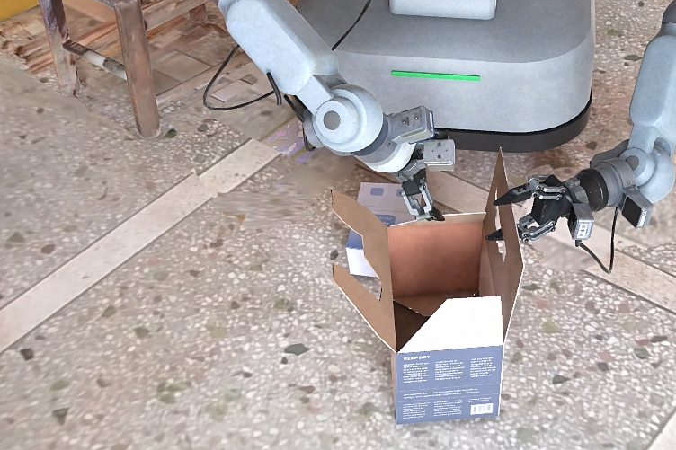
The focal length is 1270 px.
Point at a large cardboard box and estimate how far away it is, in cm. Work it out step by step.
Location: (458, 355)
Opposite edges: (357, 310), (522, 277)
Size in the image = sqrt((522 - 357)**2 + (310 - 277)**2) = 168 px
Actual size ~ 23.7 cm
Distance from the camera = focal length * actual size / size in the image = 1270 * 23.7 / 168 = 179.2 cm
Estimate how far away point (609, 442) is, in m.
1.908
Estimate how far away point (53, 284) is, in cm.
214.7
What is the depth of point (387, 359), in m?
2.029
